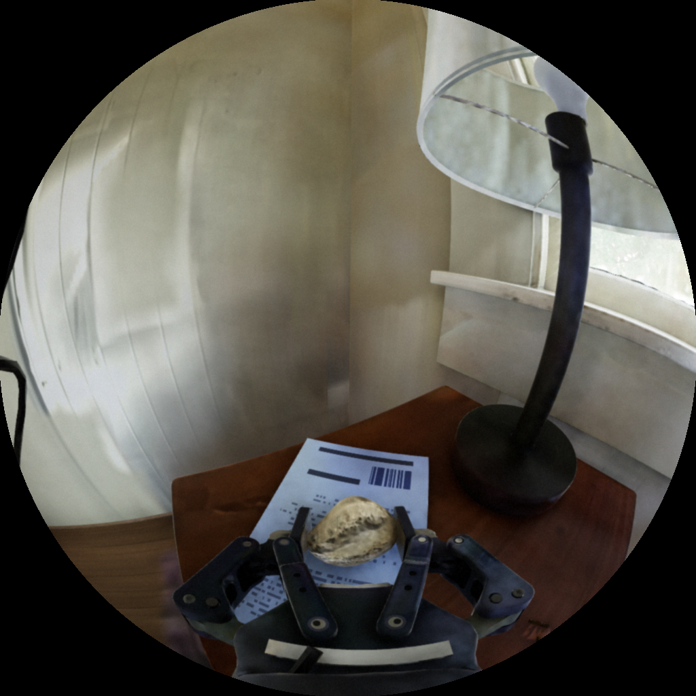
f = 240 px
Question: Distance, the spot at pixel x=371, y=101 to the white table lamp at x=501, y=447 in inches?
Answer: 29.5 in

Question: Tell me how far into the scene the white table lamp at x=501, y=447 sits, measured from the camera. (in inches)
Answer: 7.6 in

Question: what depth is the spot at pixel x=255, y=367 at
(in inches)
Answer: 22.1 in

